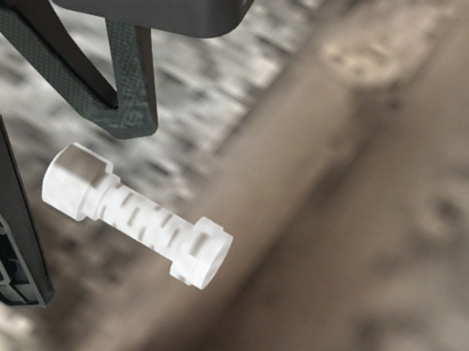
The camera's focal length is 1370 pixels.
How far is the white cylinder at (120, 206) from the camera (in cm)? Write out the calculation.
True size ≈ 5.5 cm
Edge pixels: (49, 165), (220, 264)
Apparent size = √((220 - 49)² + (264 - 165)²) = 198 px
Distance = focal length · true size / apparent size = 1370 · 5.5 / 198 = 38.1 cm
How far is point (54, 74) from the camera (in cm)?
37.9
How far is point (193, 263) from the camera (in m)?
0.370
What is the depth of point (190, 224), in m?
0.378
